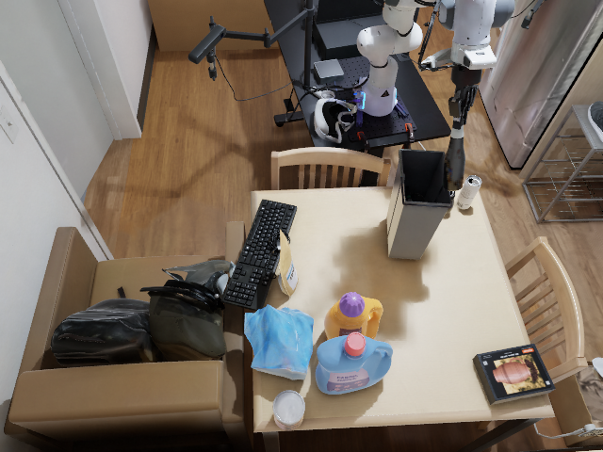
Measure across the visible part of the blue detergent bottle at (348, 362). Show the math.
Physical span ≈ 23.5 cm
Edges: (315, 372), (392, 350)
Apparent span = √((392 - 315)² + (372 - 350)²) = 80 px
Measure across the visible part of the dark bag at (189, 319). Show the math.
Physical span ≈ 23.7 cm
Edges: (149, 322), (222, 318)
Apparent span = √((222 - 149)² + (322 - 318)²) = 73 px
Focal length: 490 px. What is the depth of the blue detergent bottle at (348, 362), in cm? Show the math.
Depth = focal length · physical span / apparent span = 490 · 23.5 / 80 = 143.9 cm
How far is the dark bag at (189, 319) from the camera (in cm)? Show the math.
Depth = focal length · physical span / apparent span = 490 · 23.7 / 73 = 159.1 cm
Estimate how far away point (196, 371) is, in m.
1.464
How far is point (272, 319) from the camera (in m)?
1.501
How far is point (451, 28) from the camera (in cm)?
121.9
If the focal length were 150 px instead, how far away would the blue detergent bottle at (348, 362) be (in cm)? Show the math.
Depth = focal length · physical span / apparent span = 150 · 23.5 / 80 = 44.1 cm
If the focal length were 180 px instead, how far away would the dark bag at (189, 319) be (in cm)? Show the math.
Depth = focal length · physical span / apparent span = 180 · 23.7 / 73 = 58.4 cm
